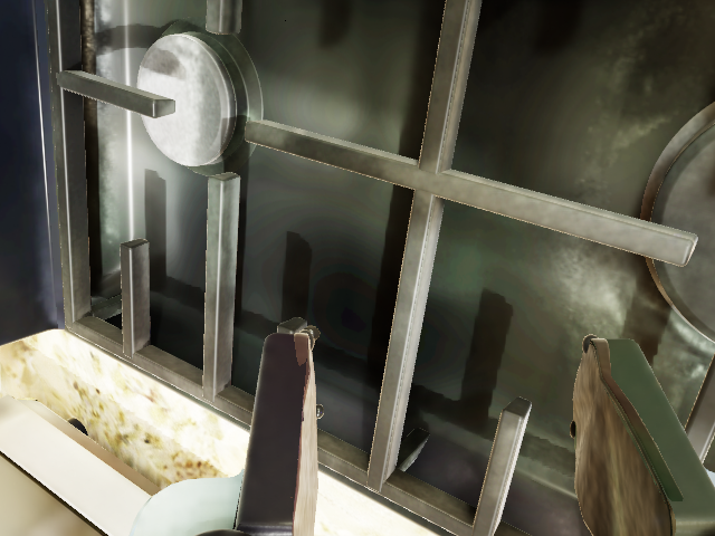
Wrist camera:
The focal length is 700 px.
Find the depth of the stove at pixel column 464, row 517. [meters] Maybe 0.272 m.
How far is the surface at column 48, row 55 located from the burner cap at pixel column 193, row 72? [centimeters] It comes to 8.2 cm.
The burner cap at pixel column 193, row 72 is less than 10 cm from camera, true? no
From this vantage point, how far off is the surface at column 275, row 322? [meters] That's 0.365 m.
